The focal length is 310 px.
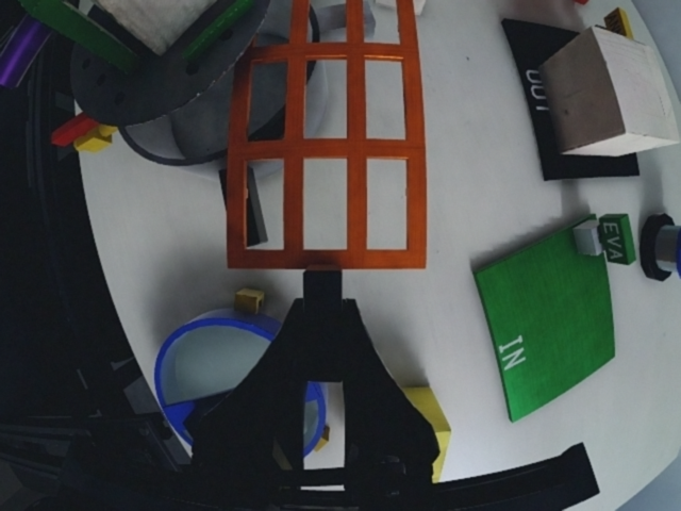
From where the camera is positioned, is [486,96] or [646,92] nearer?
[646,92]

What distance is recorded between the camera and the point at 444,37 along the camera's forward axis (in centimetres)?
20.3

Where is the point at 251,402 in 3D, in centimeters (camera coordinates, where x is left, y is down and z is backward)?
(2.3, 3.8, -7.2)

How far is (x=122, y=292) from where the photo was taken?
0.23 meters

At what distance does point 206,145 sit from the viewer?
0.693ft

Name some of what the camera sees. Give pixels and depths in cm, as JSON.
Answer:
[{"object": "green tag", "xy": [623, 243], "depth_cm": 15.6}, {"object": "large pale wooden cube", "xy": [628, 97], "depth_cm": 12.1}]

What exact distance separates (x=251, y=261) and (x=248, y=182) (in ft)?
0.20

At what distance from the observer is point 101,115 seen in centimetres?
10.5

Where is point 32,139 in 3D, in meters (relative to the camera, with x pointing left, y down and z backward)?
(0.383, -0.144, -0.233)

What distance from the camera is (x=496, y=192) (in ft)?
0.70

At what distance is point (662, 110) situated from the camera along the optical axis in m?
0.12

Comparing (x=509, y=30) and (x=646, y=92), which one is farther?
(x=509, y=30)

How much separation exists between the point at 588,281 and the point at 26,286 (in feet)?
1.98

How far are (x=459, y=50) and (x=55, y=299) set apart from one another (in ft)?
1.56

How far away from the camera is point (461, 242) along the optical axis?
21.9 cm

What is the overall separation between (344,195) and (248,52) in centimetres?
12.0

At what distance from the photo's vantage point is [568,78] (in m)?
0.16

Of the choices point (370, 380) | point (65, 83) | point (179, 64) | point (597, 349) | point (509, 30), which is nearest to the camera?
point (370, 380)
